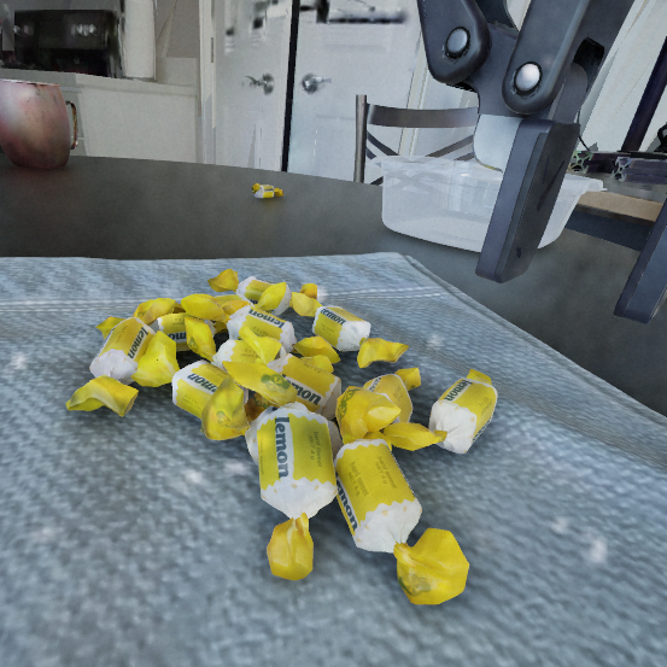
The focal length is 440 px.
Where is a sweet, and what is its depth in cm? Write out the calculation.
Pixel: (303, 451)
Opposite edges: (269, 367), (312, 552)
Size in the image = √((312 - 269)² + (552 - 367)²) = 190 px
Physical size ≈ 4.1 cm
Depth = focal length × physical size / size in the image = 440 × 4.1 / 190 = 9.5 cm
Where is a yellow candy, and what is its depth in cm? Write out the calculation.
Pixel: (473, 393)
Opposite edges: (434, 402), (467, 451)
Size in the image = √((467 - 434)² + (451 - 402)²) = 59 px
Physical size ≈ 1.6 cm
Depth = focal length × physical size / size in the image = 440 × 1.6 / 59 = 11.9 cm
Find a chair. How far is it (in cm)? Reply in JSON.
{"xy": [461, 115], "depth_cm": 126.9}
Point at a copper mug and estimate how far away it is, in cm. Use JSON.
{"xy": [35, 121], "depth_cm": 54.3}
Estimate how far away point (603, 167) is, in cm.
60.0
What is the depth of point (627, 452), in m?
0.124
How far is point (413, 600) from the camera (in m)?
0.086
